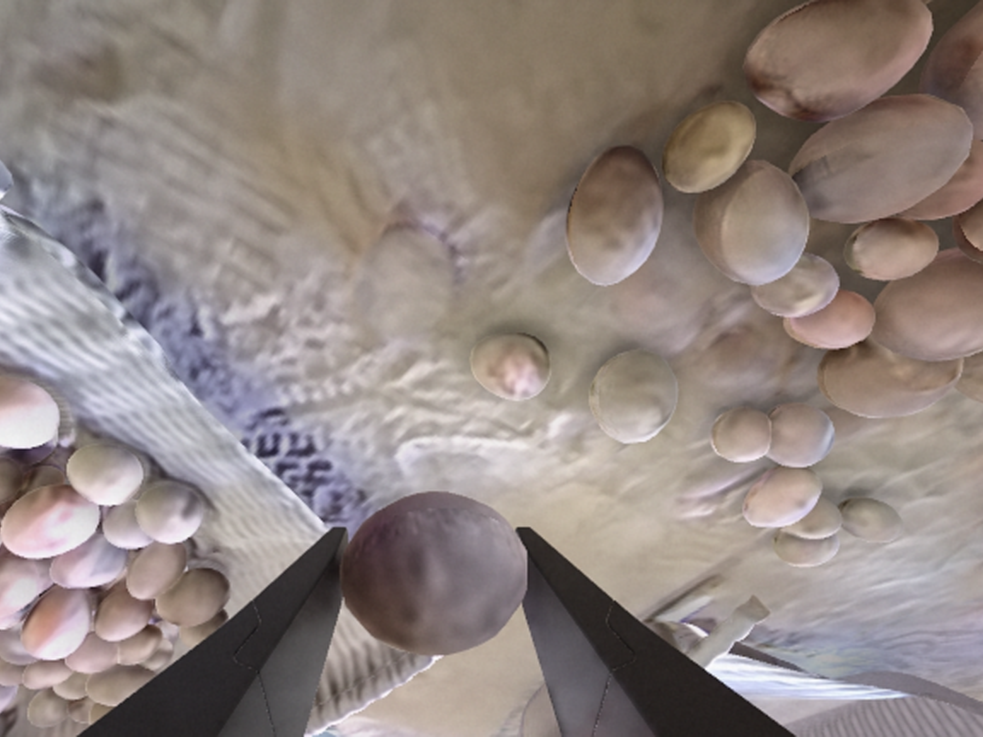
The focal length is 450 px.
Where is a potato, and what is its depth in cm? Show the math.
Pixel: (898, 133)
Edges: (860, 109), (909, 207)
Size in pixels = sqrt((909 - 860)^2 + (207 - 109)^2) = 110 px
Real size ≈ 4.1 cm
Depth = focal length * real size / size in pixels = 450 * 4.1 / 110 = 16.8 cm
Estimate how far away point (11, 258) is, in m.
0.218
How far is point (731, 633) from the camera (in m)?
0.360
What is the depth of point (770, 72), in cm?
16.0
